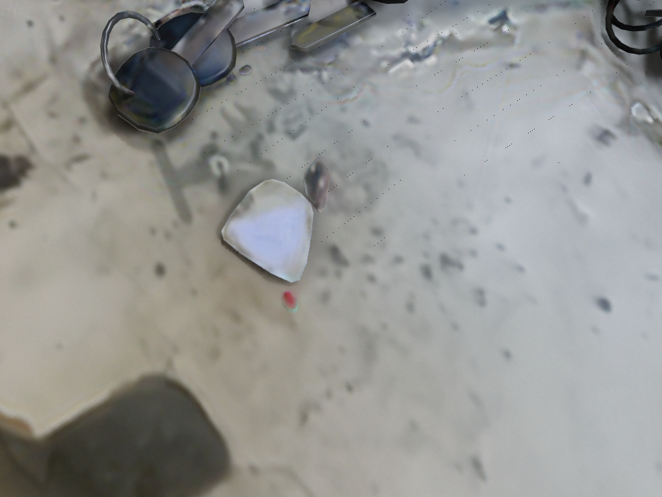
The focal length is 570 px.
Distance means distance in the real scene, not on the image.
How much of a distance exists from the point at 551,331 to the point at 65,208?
0.450 ft

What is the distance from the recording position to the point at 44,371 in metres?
0.144

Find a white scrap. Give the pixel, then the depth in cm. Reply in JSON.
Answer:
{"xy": [277, 236], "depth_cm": 15.5}

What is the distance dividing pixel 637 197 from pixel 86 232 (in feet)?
0.519

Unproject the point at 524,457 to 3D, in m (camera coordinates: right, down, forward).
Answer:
(0.052, 0.056, 0.153)

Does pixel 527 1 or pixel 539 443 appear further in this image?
pixel 527 1

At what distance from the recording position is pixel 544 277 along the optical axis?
0.535 feet

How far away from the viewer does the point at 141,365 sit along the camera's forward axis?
0.147m

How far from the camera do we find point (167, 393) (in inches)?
5.76

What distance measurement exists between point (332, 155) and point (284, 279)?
1.50 inches

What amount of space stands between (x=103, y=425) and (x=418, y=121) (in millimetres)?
119

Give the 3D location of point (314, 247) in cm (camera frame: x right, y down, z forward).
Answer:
(-0.5, 0.0, 15.7)

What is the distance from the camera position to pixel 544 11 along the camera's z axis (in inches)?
7.04

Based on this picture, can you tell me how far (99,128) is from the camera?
15.6 cm

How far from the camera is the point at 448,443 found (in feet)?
0.498

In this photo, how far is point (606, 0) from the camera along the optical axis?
18.2 centimetres
